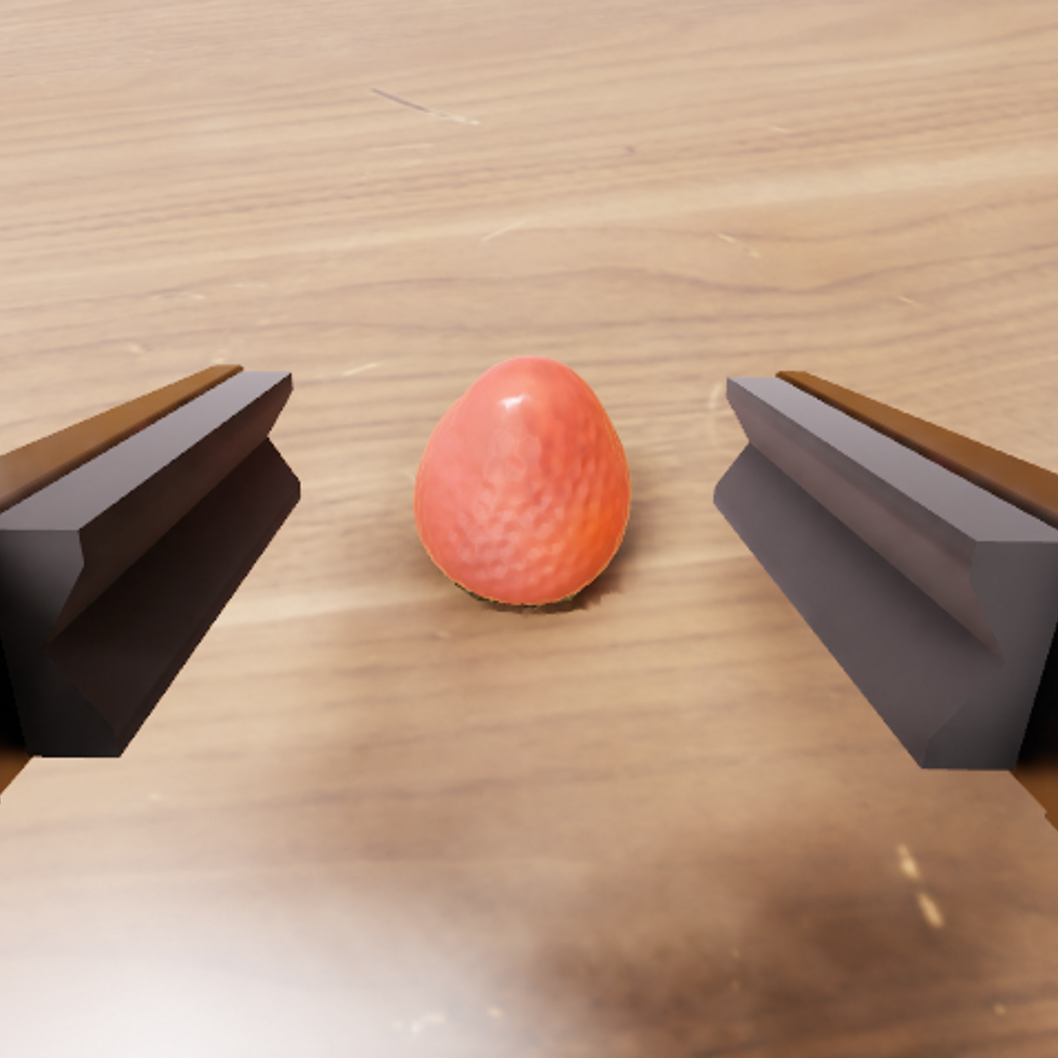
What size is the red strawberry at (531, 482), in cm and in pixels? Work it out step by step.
Actual size ~ 4.3 cm
Endpoints: (443, 571), (605, 409)
Apparent size = sqrt((605 - 443)**2 + (571 - 409)**2) = 229 px
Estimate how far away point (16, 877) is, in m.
0.138
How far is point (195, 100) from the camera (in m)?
0.251
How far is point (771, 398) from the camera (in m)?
0.106
